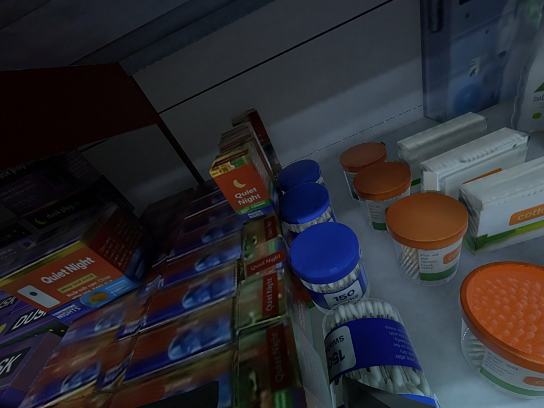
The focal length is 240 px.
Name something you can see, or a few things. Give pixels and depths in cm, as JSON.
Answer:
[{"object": "wide red box", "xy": [42, 278], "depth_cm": 27.4}]

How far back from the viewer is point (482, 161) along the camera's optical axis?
0.810ft

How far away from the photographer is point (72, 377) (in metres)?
0.229

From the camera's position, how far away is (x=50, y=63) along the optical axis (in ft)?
0.870

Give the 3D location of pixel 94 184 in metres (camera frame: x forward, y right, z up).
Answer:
(0.465, -0.323, 0.032)

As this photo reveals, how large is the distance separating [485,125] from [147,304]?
1.547ft

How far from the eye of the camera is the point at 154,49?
1.360 ft

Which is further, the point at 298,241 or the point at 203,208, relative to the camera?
the point at 203,208

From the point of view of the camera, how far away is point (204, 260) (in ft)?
0.940

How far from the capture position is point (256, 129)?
435 mm

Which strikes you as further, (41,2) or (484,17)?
(484,17)

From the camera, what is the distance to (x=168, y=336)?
0.218 m

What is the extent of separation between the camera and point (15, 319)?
362 millimetres

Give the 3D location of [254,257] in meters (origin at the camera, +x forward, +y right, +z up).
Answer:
(0.255, -0.018, -0.059)

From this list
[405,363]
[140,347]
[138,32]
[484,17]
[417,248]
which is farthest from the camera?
[484,17]

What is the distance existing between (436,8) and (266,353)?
543 mm

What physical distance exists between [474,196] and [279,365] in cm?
22.3
